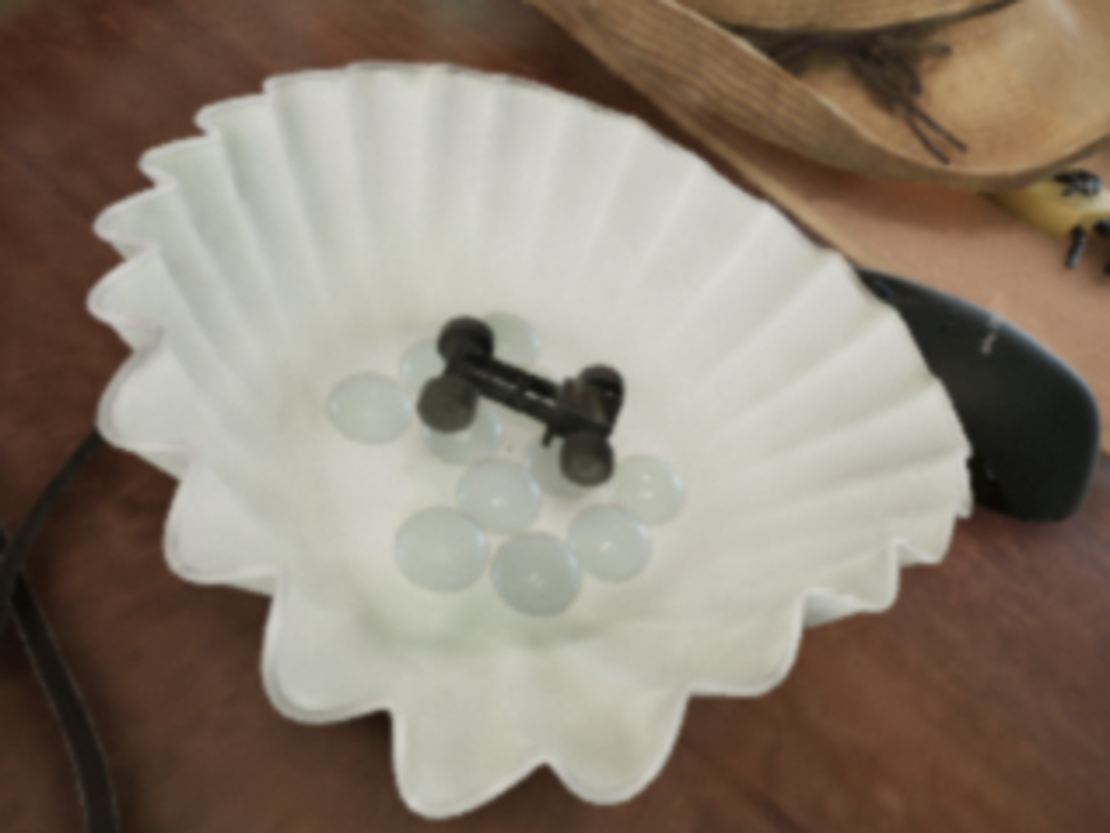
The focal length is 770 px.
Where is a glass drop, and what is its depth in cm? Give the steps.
Pixel: (621, 554)
Opposite edges: (609, 504), (609, 580)
Span in pixels = 580 − 504 = 76 px
Real span ≈ 1.5 cm
Depth = focal length × real span ÷ span in pixels = 770 × 1.5 ÷ 76 = 15.2 cm
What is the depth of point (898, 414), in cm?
15.8
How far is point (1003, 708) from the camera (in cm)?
16.9
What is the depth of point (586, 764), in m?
0.10
